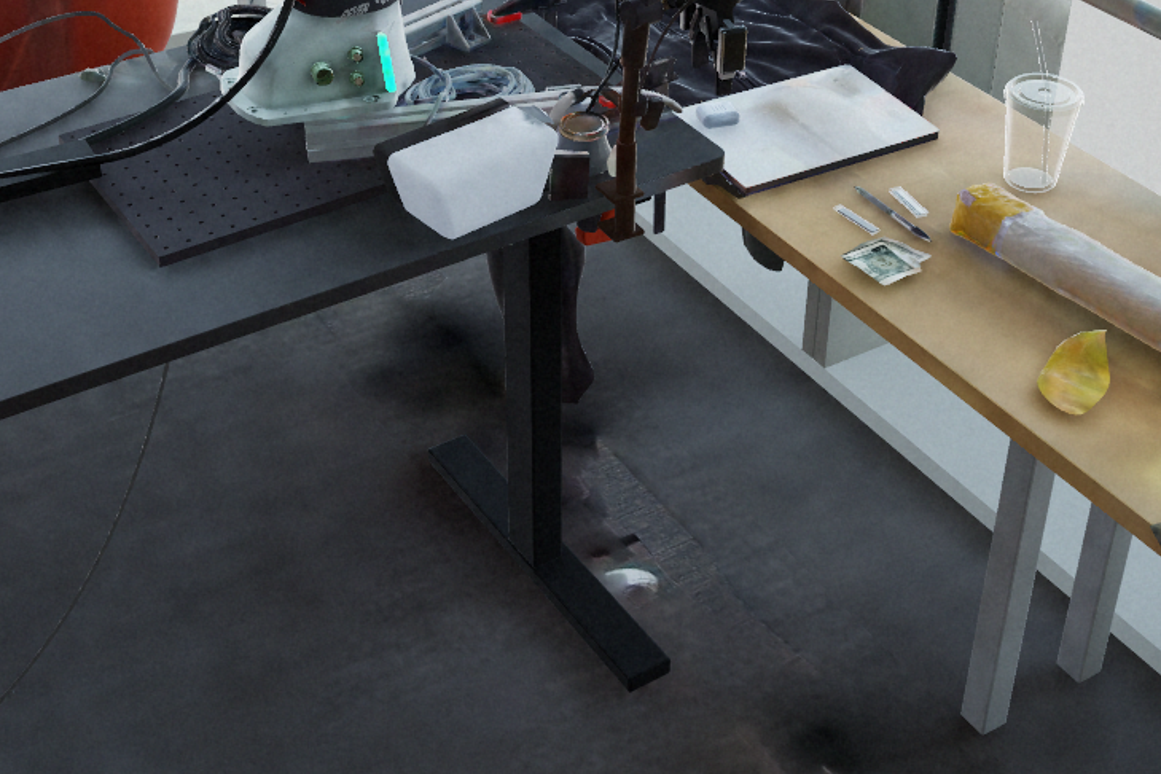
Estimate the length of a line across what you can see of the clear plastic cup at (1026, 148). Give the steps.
Real span ≈ 7.2 cm
Opposite edges: (1004, 145), (1065, 154)
Span in the image = √((1065 − 1004)² + (154 − 145)²) = 62 px
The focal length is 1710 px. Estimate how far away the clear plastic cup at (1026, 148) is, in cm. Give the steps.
Distance from the camera = focal length × real span ÷ span in the image = 1710 × 7.2 ÷ 62 = 198.6 cm
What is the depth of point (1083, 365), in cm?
178.2
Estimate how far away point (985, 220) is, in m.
1.97
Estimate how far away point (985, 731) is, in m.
2.32
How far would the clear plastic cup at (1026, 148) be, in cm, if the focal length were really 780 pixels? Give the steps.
Distance from the camera = focal length × real span ÷ span in the image = 780 × 7.2 ÷ 62 = 90.6 cm
